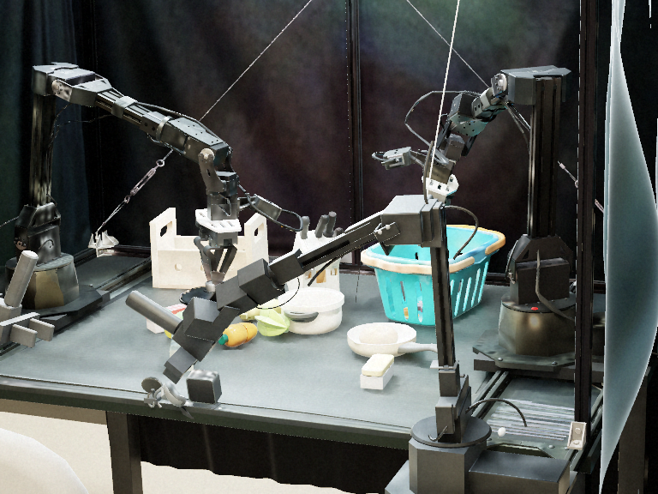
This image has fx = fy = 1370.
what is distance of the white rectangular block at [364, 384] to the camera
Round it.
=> ~7 ft
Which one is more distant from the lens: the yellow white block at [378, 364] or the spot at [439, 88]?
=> The spot at [439, 88]
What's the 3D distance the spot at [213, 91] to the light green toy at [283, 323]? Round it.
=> ~2 ft
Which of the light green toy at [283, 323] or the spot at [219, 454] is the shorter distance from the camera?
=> The light green toy at [283, 323]
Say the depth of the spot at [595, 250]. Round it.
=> ~9 ft
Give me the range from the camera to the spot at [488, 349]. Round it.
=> ~7 ft
